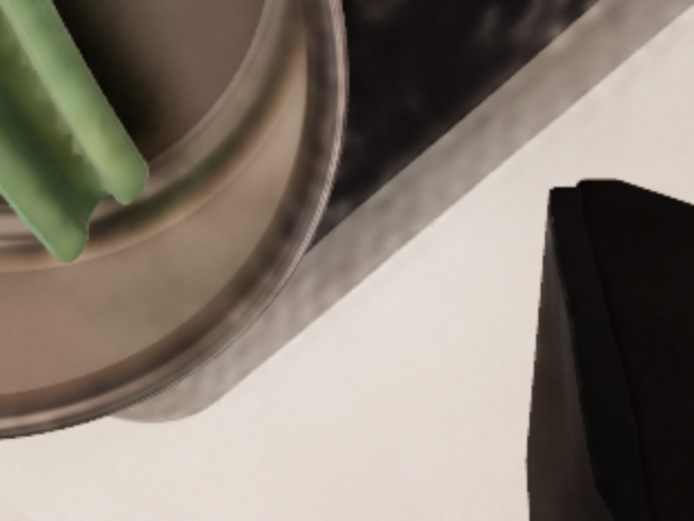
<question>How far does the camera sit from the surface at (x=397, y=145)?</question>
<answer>20cm</answer>
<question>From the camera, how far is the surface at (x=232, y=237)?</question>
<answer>18cm</answer>
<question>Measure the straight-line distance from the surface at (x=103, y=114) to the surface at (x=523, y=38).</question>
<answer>5cm</answer>
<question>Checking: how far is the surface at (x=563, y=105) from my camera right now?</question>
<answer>19cm</answer>
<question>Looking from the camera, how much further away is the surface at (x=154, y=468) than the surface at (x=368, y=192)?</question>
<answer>4cm</answer>
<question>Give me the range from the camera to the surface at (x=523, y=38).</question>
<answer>19cm</answer>
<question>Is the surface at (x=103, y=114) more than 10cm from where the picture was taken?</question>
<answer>yes</answer>
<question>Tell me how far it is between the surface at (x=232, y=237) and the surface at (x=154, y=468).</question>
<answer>6cm</answer>
